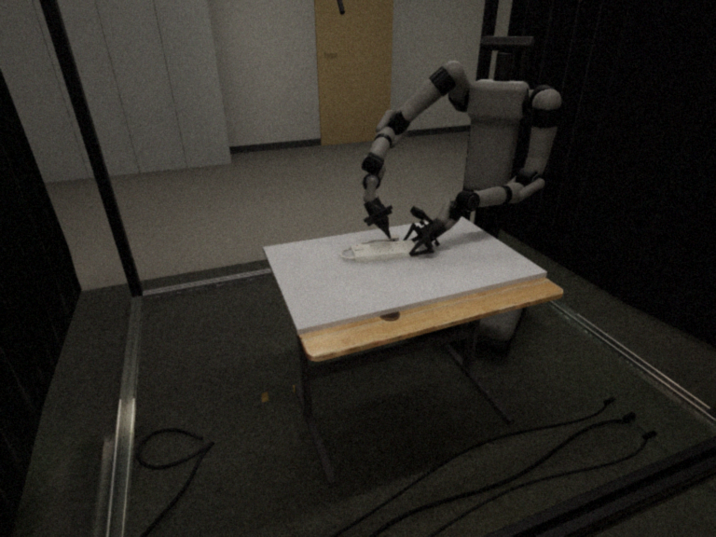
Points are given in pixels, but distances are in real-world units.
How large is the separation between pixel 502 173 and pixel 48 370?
1.991 meters

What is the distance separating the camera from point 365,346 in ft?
3.583

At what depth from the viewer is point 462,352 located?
1.941 m

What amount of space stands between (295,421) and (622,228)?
1.805 meters

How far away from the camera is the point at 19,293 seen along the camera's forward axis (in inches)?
63.56

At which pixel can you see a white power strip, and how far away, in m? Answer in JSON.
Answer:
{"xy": [362, 252], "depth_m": 1.435}

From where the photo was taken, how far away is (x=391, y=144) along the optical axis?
155.6 centimetres

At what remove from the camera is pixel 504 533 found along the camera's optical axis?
541 millimetres

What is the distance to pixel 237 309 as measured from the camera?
7.375 feet

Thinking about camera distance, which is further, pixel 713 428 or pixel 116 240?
pixel 116 240

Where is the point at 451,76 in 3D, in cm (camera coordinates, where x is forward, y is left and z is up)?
(154.3, -33.4, 68.2)

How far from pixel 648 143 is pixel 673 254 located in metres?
0.517

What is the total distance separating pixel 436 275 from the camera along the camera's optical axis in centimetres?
134.9

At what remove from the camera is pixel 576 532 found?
546 millimetres

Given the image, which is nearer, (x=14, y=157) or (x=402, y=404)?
(x=402, y=404)

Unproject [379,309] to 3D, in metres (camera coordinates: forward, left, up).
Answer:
(1.189, -0.060, -0.114)

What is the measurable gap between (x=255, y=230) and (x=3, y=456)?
2.032 metres

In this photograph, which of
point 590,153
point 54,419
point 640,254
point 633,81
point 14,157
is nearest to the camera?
point 54,419
